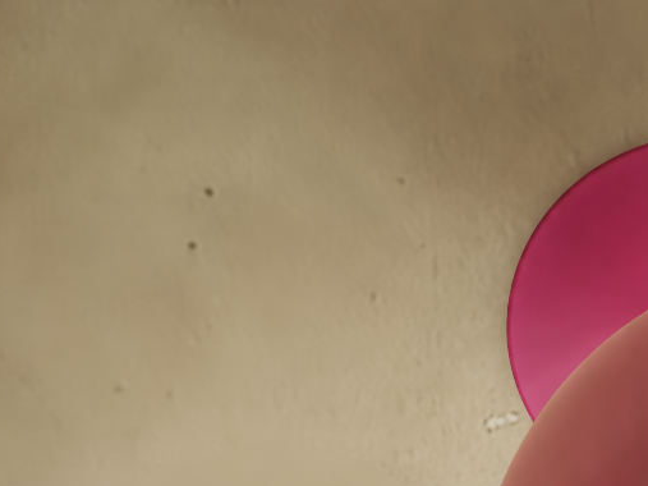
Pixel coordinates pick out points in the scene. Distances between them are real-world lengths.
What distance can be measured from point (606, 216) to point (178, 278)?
0.279 feet

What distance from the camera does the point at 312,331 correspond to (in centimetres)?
25.4

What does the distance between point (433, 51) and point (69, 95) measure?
7.1 cm

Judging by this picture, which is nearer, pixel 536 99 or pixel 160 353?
pixel 536 99

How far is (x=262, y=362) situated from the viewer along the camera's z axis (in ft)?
0.843

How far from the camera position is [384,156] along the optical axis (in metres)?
0.244

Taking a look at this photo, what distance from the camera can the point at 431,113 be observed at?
0.241 metres

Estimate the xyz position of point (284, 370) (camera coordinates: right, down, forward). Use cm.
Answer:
(-0.8, 2.5, 25.6)

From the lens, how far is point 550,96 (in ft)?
0.778

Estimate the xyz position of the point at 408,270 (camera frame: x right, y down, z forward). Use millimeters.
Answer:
(16, 5, 248)

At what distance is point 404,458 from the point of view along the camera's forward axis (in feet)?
0.841

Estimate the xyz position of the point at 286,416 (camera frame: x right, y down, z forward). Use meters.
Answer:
(-0.007, 0.035, 0.258)

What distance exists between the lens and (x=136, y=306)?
0.849 ft

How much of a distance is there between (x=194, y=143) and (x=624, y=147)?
0.271 ft

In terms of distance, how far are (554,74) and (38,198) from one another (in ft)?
0.341

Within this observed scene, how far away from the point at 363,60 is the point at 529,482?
5.58 inches

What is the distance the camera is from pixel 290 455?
26.0 cm

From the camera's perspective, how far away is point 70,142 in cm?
25.4
